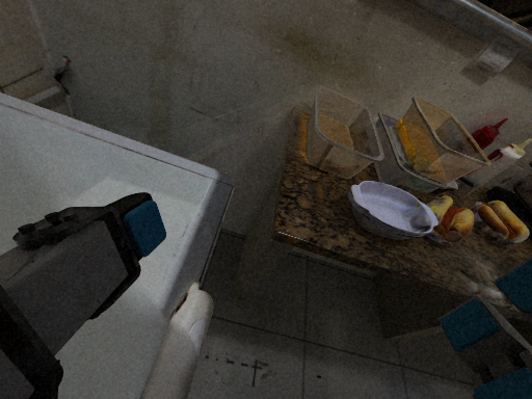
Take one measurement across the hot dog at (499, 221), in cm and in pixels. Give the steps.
Physical size ~ 12.3 cm
Edges: (484, 237), (511, 210)
Apparent size = sqrt((511 - 484)**2 + (237 - 210)**2) = 38 px
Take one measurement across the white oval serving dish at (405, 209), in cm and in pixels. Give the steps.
Physical size ~ 22.3 cm
Edges: (350, 187), (433, 228)
Apparent size = sqrt((433 - 350)**2 + (228 - 187)**2) = 93 px
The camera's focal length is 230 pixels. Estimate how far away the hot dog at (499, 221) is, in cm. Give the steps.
Depth = focal length * physical size / apparent size = 230 * 12.3 / 38 = 74.4 cm
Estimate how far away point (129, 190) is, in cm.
42.4
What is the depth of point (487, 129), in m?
0.753
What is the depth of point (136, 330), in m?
0.304
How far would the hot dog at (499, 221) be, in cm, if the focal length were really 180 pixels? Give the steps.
Depth = focal length * physical size / apparent size = 180 * 12.3 / 38 = 58.3 cm
